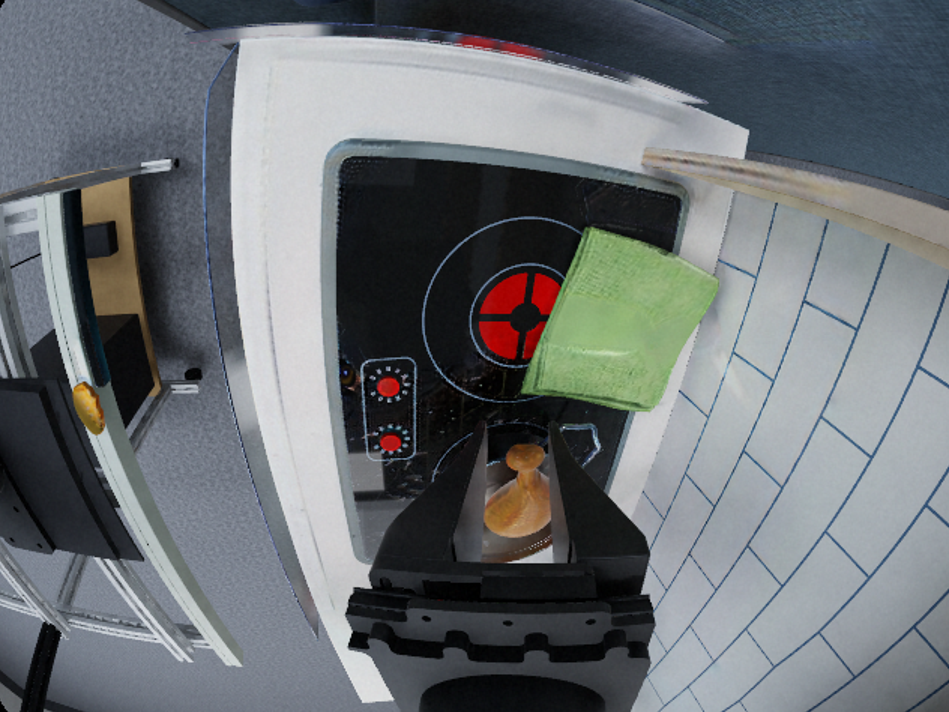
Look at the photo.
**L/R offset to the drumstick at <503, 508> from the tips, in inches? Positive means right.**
-0.4

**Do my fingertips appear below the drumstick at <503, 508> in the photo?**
nope

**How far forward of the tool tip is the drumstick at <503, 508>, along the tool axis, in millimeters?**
42

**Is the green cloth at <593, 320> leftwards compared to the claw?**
nope

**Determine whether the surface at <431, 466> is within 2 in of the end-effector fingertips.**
nope

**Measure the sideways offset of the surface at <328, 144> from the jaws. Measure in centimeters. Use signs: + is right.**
-8.4

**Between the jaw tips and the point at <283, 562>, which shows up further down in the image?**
the point at <283, 562>

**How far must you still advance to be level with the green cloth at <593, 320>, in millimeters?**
70

